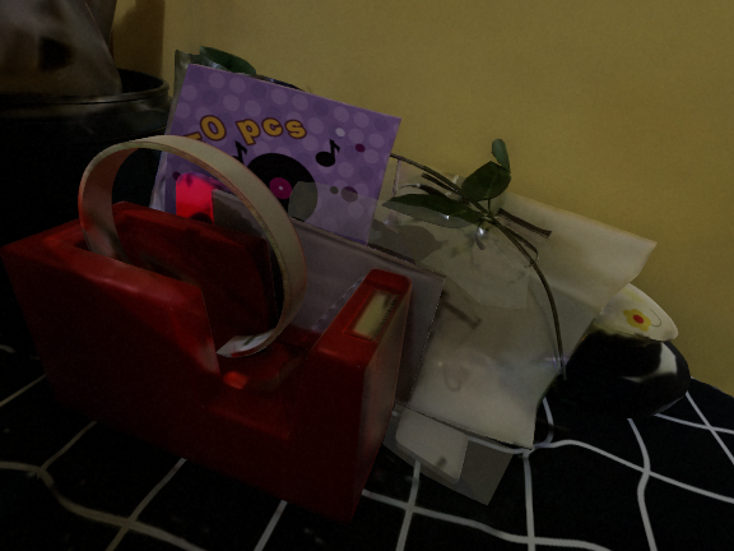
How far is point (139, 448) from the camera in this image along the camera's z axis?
0.155 metres

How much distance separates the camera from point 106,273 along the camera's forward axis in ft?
0.405

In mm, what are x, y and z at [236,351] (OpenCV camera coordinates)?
(-50, 29, 150)

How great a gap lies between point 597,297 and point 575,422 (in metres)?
0.061

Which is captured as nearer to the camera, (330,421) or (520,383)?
(330,421)

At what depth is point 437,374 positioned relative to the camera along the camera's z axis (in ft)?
0.574

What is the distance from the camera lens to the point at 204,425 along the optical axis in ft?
0.435

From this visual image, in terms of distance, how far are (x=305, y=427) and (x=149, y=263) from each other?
103mm

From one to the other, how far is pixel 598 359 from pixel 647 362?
25 millimetres

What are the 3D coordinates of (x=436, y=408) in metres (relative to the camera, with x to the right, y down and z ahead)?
(0.032, 0.060, 0.172)

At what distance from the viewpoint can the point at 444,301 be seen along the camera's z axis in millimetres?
186

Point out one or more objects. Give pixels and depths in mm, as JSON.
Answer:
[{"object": "green artificial leaf branch", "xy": [474, 188], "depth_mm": 185}, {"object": "red tape dispenser", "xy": [204, 286], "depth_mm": 161}]

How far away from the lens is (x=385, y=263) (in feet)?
0.471

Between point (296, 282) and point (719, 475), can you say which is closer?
point (296, 282)

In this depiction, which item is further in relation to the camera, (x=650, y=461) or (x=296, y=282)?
(x=650, y=461)

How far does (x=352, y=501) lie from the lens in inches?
5.02

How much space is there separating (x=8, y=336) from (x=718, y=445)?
34.9 centimetres

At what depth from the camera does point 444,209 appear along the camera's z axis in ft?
0.552
